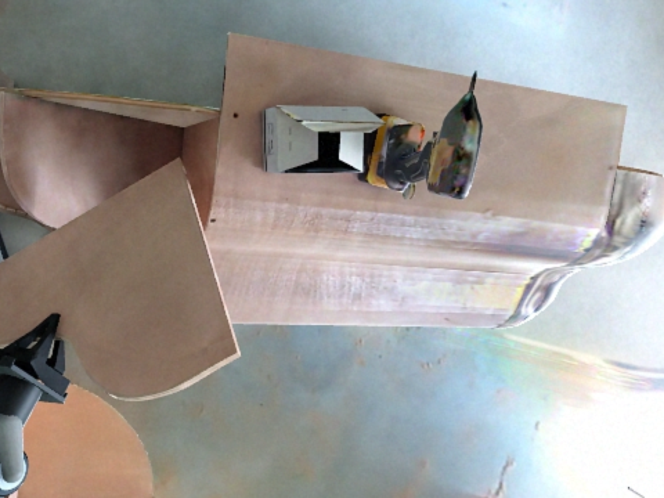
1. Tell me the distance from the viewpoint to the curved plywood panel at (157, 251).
84.5 centimetres.
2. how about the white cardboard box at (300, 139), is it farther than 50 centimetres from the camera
Yes.
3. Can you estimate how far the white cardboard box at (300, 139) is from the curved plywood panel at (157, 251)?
24.8 centimetres.
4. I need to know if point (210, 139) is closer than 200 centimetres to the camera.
Yes.
